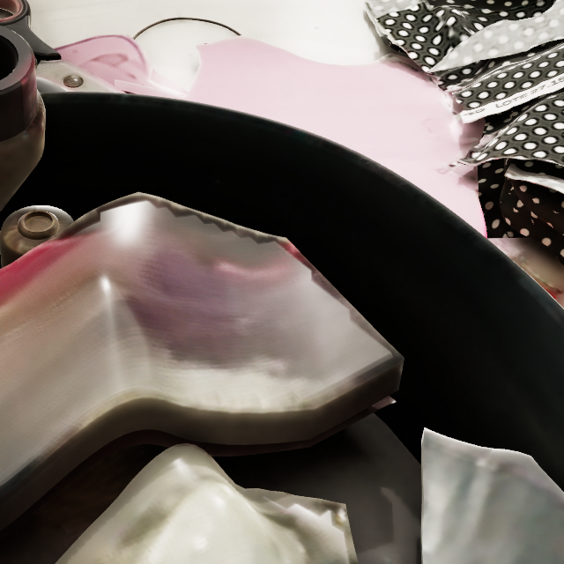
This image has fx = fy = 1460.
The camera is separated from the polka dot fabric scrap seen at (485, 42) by 62.1 cm.
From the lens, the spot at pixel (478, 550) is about 36.2 cm away.
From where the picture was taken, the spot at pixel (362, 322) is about 41.3 cm away.
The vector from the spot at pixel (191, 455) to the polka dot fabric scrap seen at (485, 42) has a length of 30.6 cm.
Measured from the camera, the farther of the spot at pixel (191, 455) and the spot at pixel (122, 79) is the spot at pixel (122, 79).
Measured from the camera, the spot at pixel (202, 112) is 44.8 cm away.
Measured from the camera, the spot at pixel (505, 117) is 57.1 cm away.
